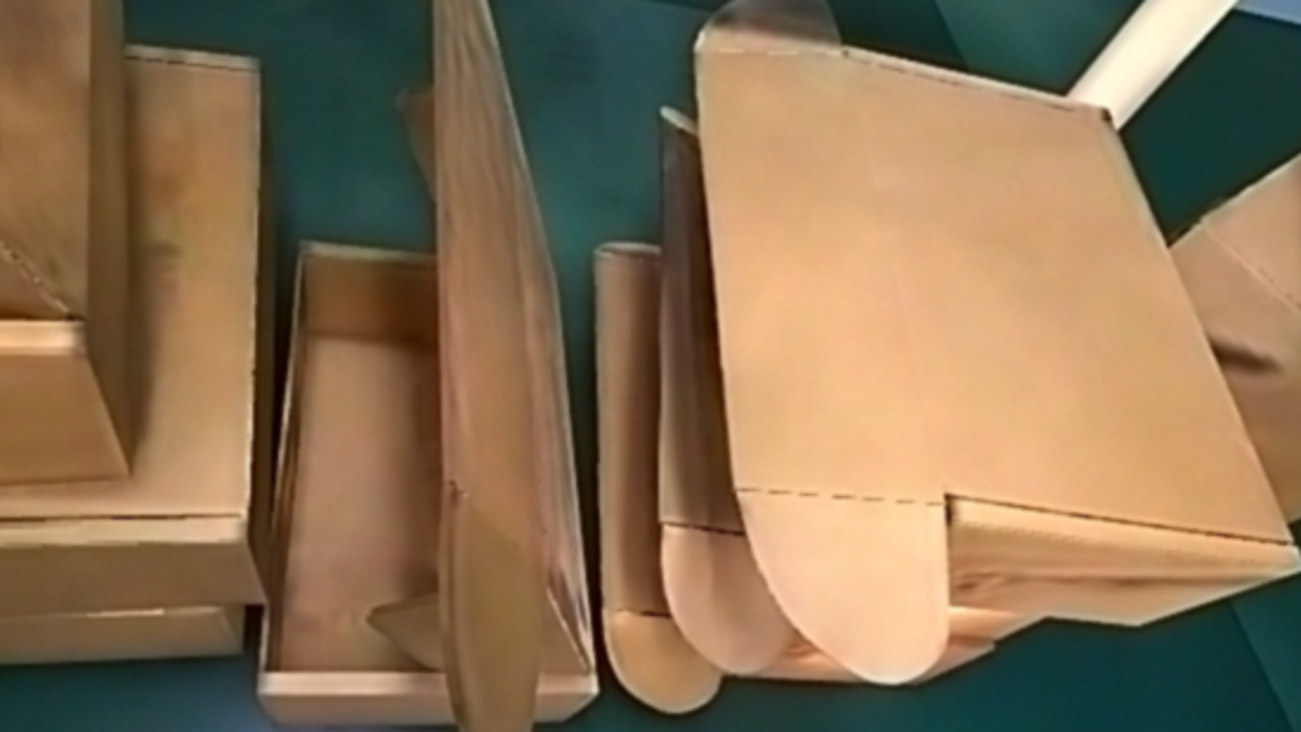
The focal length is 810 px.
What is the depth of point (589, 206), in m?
0.478
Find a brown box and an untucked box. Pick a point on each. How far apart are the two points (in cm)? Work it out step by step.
Brown box: at (404, 428), depth ≈ 36.9 cm
Untucked box: at (955, 397), depth ≈ 22.1 cm
Gap in the image plane ≈ 18.3 cm
Depth gap = 36.9 − 22.1 = 14.8 cm
Distance = √(gap in the image plane² + depth gap²) = √(18.3² + 14.8²) = 23.5 cm
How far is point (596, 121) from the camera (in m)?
0.517
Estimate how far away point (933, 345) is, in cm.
22.9
